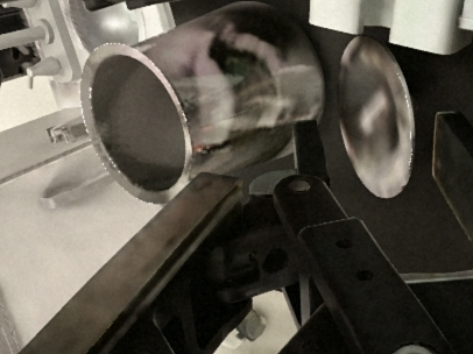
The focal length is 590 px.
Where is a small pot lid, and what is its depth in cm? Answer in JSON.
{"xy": [374, 70], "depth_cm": 18.8}
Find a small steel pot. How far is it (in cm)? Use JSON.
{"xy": [216, 105], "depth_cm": 18.0}
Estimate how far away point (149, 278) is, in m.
0.094
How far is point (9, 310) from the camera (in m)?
0.574
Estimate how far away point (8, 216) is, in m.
0.573
